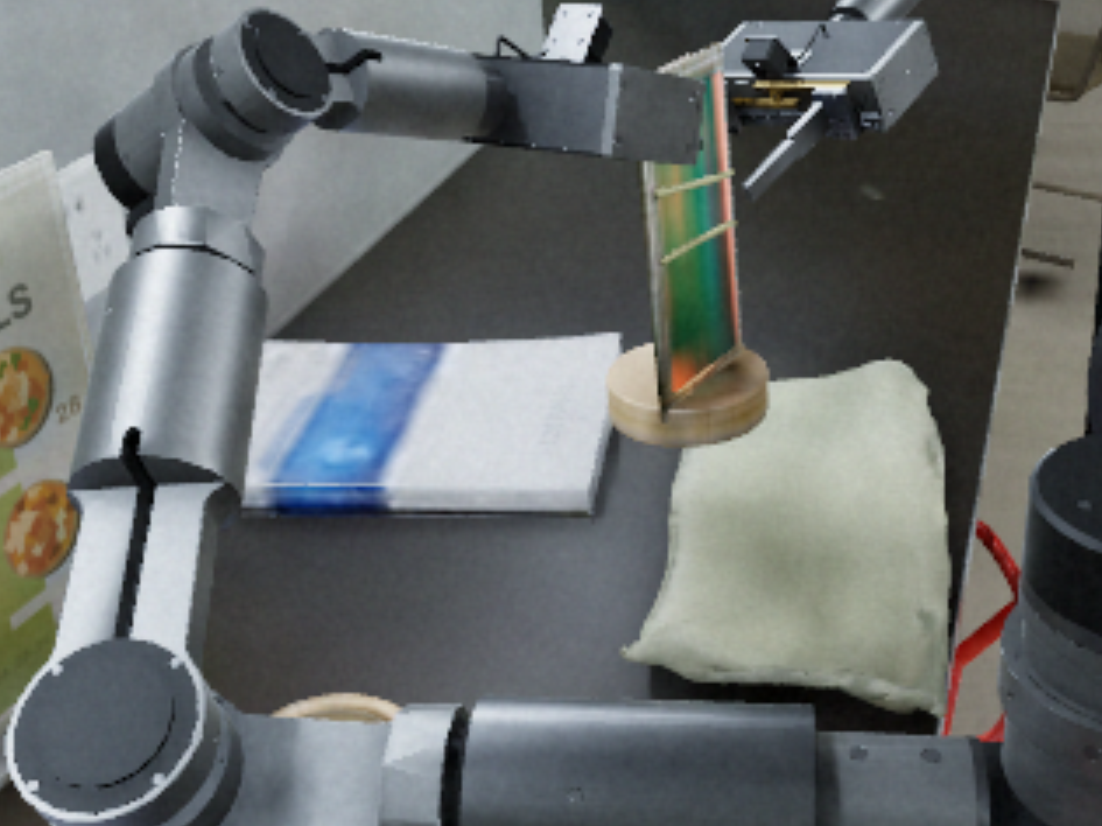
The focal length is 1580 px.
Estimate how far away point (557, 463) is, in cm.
109.1
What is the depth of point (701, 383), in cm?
98.0
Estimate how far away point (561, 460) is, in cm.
109.5
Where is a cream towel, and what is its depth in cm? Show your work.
Position in the image: (827, 561)
Edge pixels: (671, 501), (947, 544)
Span in pixels = √((947 - 671)² + (544 - 501)²) = 279 px
True span ≈ 18.5 cm
Distance from the camera = focal length × true span / span in pixels = 1580 × 18.5 / 279 = 104.8 cm
